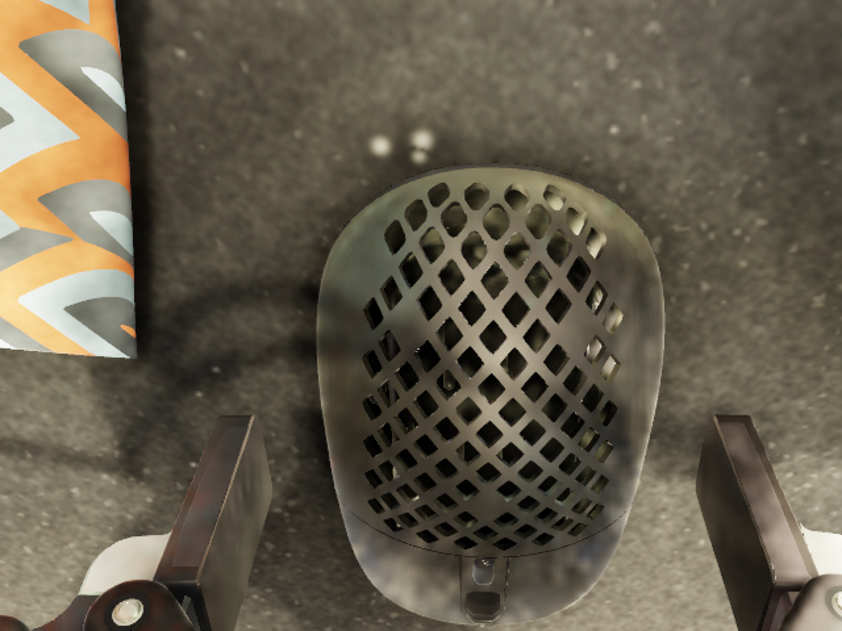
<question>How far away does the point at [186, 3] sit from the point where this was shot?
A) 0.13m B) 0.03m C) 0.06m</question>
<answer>A</answer>
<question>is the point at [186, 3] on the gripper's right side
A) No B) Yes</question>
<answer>A</answer>
